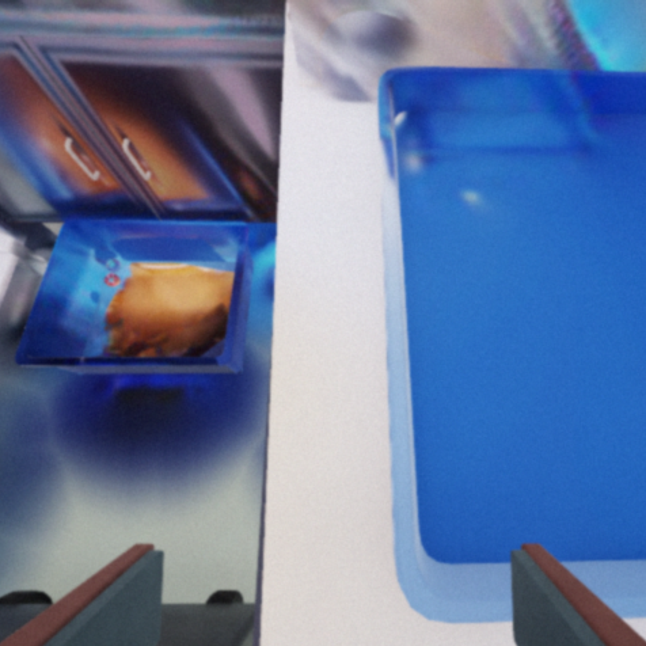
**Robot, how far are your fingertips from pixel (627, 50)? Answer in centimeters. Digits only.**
42.6

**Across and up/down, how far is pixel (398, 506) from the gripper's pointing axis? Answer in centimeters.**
right by 2.3 / down by 1.7

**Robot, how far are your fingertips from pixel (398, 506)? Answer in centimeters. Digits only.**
8.3

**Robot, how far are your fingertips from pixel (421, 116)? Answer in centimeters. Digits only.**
32.8

